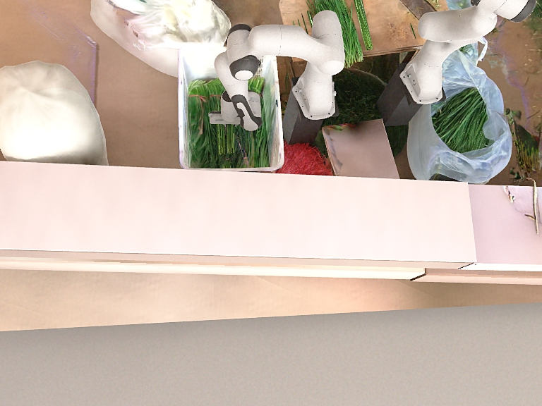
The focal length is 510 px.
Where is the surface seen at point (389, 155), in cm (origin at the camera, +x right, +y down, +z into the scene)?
(55.9, -22.5, 240.4)

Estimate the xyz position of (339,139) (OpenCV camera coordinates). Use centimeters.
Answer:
(32.5, -30.2, 240.3)

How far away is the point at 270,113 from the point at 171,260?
0.998 m

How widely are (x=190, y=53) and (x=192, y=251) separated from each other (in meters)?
1.112

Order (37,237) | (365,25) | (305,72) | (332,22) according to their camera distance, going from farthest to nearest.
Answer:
(365,25)
(305,72)
(332,22)
(37,237)

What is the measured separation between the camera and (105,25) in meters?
2.609

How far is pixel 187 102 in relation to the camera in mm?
2600

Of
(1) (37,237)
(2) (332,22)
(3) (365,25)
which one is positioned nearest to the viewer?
(1) (37,237)

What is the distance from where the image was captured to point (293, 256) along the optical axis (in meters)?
1.839

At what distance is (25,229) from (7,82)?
1.739 ft

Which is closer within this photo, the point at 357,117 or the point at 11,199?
the point at 11,199

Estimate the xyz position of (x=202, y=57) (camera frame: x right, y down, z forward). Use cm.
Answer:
(-33.3, -71.2, 248.4)

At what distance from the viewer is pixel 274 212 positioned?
187.9 cm

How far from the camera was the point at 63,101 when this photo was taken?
5.958 ft

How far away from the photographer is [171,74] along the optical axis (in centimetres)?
261.1

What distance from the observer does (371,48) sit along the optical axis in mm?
2330

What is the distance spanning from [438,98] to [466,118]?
0.310 metres

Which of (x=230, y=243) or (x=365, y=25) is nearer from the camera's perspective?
(x=230, y=243)

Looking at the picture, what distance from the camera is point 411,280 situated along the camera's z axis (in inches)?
100.24

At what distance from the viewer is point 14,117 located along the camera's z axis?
1769 millimetres

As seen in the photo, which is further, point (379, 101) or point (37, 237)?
point (379, 101)

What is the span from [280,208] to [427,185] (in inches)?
23.18

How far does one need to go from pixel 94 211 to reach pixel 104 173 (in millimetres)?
146
